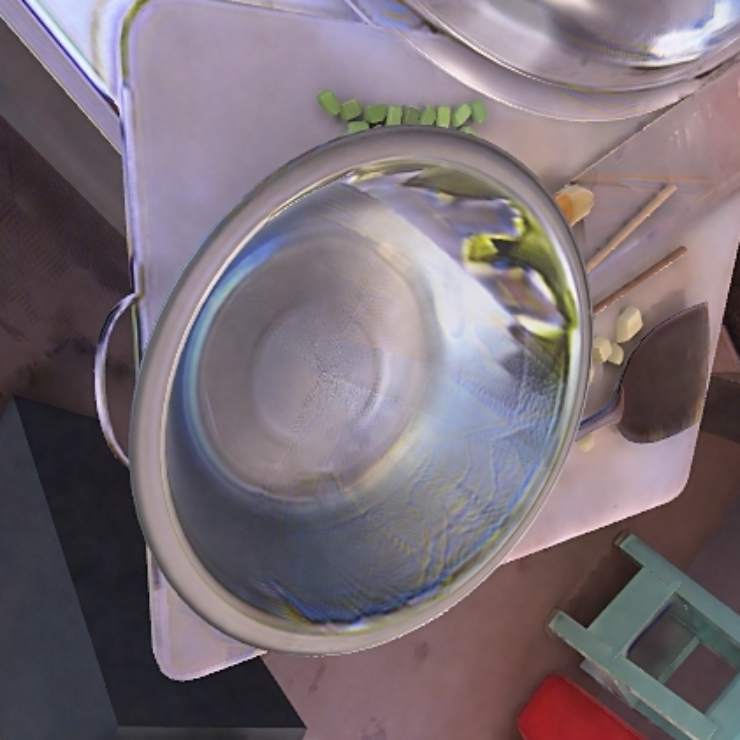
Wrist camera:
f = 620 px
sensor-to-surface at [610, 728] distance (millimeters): 1706
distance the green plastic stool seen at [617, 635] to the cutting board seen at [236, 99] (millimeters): 1791
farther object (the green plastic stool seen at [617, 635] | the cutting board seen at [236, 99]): green plastic stool
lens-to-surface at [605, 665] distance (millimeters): 1673
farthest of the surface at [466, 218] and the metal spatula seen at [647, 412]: metal spatula seen at [647, 412]
